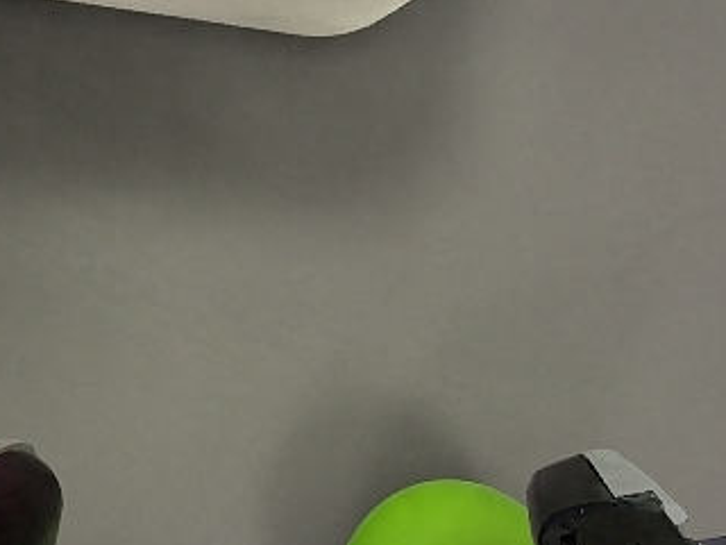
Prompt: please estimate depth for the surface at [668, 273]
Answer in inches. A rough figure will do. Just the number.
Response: 12

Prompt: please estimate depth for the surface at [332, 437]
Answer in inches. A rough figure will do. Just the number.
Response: 11

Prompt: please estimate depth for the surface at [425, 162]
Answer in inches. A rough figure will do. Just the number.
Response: 11

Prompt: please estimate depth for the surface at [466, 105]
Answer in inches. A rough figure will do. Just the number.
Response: 11

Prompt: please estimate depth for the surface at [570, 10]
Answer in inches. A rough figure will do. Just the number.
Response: 11

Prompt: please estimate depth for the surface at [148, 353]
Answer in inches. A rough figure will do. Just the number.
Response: 10

